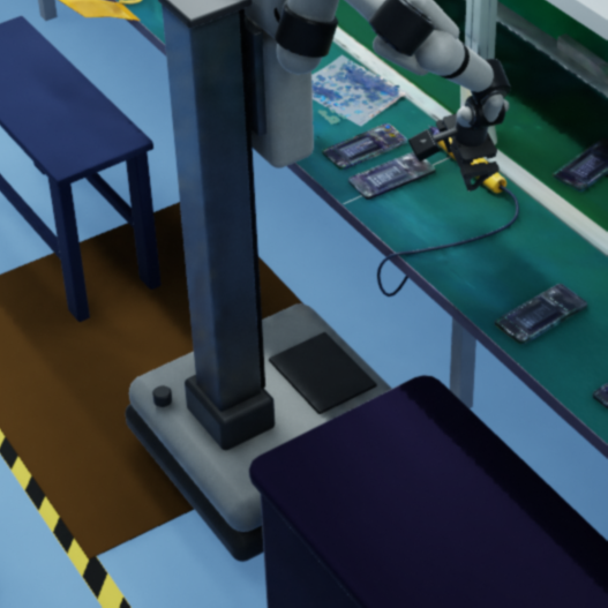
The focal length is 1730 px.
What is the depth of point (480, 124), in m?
2.91
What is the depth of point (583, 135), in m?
3.40
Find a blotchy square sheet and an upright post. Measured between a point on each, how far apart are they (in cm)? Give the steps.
Blotchy square sheet: pixel (366, 96), depth: about 353.4 cm
Upright post: pixel (479, 2), depth: about 317.5 cm
Offset in the image plane: about 23.1 cm
Depth offset = 353.4 - 317.5 = 35.9 cm
Distance = sqrt(offset in the image plane^2 + depth offset^2) = sqrt(23.1^2 + 35.9^2) = 42.7 cm
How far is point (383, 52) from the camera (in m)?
2.67
